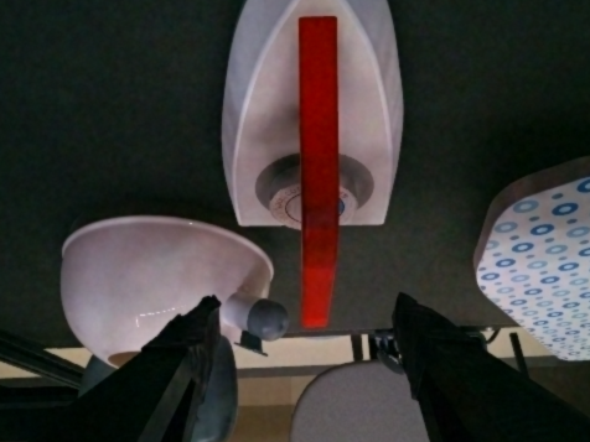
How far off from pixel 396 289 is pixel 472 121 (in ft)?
0.570

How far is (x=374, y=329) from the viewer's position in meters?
0.414

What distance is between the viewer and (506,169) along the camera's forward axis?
21.1 cm

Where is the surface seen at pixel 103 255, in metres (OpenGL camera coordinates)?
(-0.094, -0.017, -0.215)

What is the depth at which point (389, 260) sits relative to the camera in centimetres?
29.2

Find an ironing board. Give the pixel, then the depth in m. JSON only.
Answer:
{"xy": [580, 240], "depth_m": 0.197}

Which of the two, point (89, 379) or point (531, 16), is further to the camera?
point (89, 379)

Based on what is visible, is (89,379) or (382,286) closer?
(89,379)

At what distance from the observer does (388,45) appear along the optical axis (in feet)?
0.446

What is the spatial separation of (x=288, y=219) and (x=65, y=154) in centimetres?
10.7

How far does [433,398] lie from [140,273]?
0.146m

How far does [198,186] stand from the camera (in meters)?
0.220

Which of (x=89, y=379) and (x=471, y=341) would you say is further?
(x=89, y=379)

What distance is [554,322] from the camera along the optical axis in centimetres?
29.0

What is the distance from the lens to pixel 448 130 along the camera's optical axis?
18.8cm

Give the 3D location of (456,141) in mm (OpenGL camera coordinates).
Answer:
(71, 35, -194)

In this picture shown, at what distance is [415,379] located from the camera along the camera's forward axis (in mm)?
122

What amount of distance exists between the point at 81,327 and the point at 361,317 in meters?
0.233
